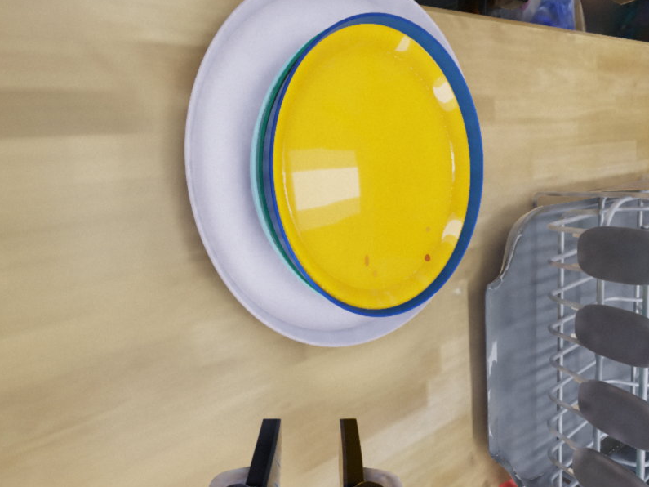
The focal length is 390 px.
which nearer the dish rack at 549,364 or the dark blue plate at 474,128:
The dark blue plate.
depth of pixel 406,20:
9.4 in.
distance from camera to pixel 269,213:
8.4 in.
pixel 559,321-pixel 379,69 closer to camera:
Pixel 379,69.
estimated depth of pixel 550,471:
17.0 in.
